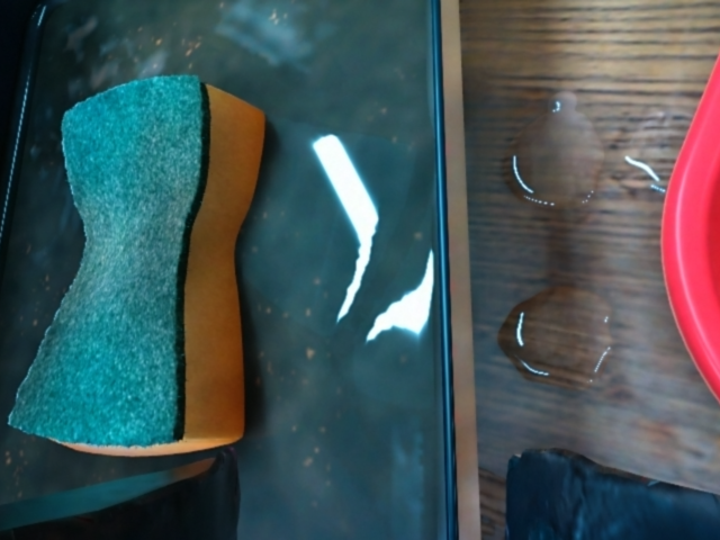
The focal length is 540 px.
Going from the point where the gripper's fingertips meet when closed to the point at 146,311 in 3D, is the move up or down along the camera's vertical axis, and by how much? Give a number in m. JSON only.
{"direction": "up", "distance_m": 0.022}

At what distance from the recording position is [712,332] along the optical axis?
88 millimetres

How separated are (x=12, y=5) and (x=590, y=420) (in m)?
0.244

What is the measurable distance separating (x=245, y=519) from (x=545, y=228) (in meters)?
0.097

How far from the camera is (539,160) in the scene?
0.124m

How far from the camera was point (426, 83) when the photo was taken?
13.2cm

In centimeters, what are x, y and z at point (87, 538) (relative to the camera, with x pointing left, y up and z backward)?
(1.8, -1.7, -3.5)

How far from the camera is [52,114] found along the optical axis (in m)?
0.197

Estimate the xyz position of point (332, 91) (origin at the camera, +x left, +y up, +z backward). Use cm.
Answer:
(0.7, 4.7, -14.4)

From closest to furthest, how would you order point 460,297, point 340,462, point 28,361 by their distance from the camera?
point 460,297 < point 340,462 < point 28,361

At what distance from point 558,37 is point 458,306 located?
7.8cm

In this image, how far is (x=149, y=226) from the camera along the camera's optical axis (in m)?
0.137

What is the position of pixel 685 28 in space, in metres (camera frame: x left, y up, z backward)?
(-0.070, 0.052, -0.118)

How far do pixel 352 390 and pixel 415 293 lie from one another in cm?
2.6

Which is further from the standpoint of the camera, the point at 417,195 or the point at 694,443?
the point at 417,195

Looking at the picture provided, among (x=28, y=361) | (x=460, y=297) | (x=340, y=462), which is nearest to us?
(x=460, y=297)

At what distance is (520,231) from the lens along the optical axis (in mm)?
124

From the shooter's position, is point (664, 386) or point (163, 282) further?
point (163, 282)

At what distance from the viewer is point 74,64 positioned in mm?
198

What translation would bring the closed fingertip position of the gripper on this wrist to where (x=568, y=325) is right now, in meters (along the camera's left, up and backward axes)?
(-0.042, 0.020, -0.036)

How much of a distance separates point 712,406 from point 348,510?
7.5 cm

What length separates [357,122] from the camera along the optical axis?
137mm

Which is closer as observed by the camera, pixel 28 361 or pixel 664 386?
pixel 664 386

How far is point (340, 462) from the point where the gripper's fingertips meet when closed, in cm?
4.5

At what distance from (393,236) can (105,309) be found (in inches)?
2.88

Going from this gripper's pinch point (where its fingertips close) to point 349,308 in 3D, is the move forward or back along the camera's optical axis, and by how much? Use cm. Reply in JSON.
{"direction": "forward", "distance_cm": 4.9}

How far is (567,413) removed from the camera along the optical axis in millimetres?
111
